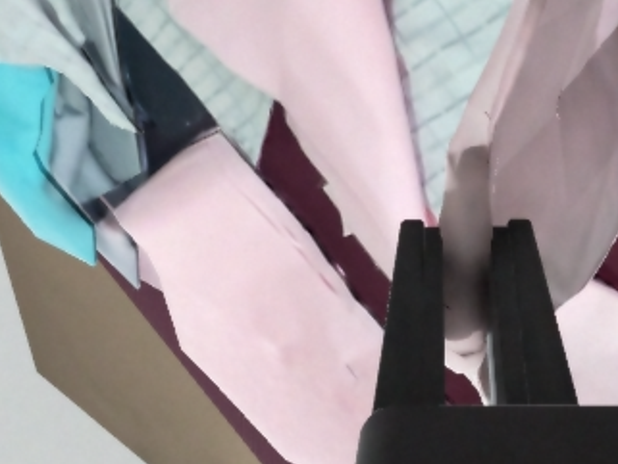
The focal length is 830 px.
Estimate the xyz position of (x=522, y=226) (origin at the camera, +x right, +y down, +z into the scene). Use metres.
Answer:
(0.037, -0.001, 0.139)

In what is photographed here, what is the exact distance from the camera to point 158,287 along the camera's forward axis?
0.618 m

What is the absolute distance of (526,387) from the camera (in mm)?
114

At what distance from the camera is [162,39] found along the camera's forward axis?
44.5 centimetres

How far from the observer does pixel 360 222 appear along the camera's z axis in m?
0.420

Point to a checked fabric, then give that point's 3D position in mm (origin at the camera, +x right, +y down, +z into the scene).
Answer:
(235, 95), at (-36, -70, 428)

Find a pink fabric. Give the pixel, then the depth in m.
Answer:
(235, 310), 0.516 m

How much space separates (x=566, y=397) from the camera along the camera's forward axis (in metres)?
0.111

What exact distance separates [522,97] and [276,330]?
351mm

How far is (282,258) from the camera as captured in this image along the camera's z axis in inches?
18.02

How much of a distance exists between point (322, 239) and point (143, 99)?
137mm

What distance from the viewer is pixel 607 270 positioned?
0.330 metres

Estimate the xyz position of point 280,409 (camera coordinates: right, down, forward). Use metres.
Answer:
(-0.016, 0.113, 0.557)

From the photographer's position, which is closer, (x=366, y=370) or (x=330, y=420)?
(x=366, y=370)

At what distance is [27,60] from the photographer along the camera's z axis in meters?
0.484

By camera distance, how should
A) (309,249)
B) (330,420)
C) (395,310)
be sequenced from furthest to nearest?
(330,420), (309,249), (395,310)

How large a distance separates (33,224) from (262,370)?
7.81 inches

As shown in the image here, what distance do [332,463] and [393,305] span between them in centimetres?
44.5
